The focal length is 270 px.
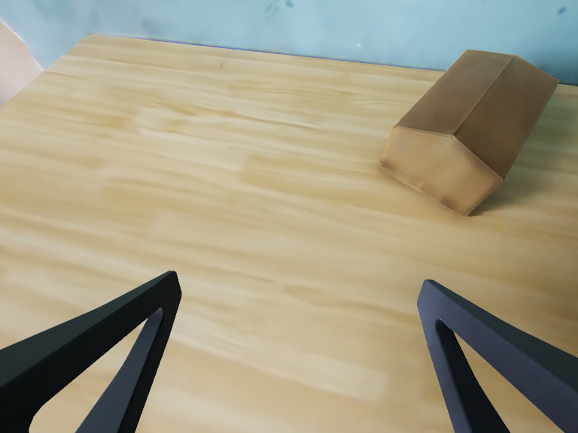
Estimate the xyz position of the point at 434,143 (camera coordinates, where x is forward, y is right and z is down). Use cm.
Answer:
(19.9, 10.8, -5.4)

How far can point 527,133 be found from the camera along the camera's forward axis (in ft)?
0.674

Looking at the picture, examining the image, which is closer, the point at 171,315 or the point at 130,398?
the point at 130,398

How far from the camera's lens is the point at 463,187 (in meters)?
0.207

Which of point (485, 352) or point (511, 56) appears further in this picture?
point (511, 56)

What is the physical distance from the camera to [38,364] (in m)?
0.054

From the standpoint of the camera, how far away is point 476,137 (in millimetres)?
192

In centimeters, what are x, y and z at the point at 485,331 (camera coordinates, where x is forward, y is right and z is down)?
(7.2, 5.3, 3.1)

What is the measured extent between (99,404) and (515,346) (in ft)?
0.385

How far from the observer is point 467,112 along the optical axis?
0.656 ft

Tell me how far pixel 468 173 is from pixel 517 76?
0.116 meters

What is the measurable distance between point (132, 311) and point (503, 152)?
0.243 metres

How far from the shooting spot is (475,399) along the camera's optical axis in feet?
0.271

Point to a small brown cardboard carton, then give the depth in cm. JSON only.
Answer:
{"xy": [484, 120], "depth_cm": 20.0}

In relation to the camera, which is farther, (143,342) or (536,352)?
(143,342)

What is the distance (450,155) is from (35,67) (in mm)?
979

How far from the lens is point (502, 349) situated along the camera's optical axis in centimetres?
6.6

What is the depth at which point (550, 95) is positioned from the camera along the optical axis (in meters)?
0.229
